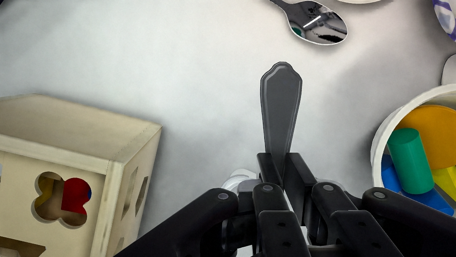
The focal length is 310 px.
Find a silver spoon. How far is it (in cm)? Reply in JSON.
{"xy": [319, 19], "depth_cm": 31.9}
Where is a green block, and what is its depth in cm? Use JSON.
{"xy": [404, 148], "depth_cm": 28.9}
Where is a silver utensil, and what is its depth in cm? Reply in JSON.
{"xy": [285, 78], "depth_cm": 16.4}
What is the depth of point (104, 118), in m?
0.299
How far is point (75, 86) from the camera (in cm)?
33.1
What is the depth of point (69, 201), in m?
0.311
